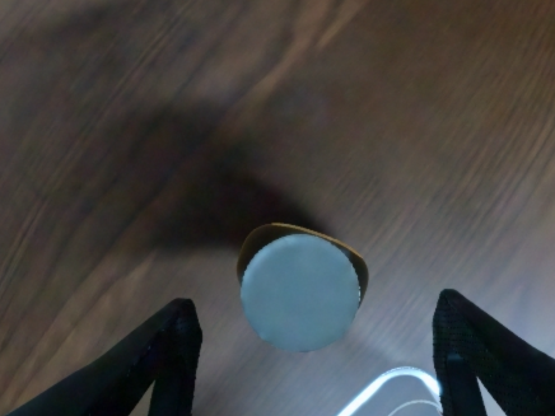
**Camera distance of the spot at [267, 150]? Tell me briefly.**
215 millimetres.

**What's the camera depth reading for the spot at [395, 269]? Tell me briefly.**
The spot at [395, 269] sits about 205 millimetres away.

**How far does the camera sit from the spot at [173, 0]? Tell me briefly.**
The depth is 228 millimetres.

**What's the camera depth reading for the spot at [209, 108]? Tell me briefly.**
220 millimetres.

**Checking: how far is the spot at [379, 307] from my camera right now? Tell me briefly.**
Roughly 204 millimetres from the viewpoint.

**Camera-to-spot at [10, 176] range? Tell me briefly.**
Close to 228 millimetres.

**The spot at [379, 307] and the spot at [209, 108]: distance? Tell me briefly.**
It's about 145 millimetres.

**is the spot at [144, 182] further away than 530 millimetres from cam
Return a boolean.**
False

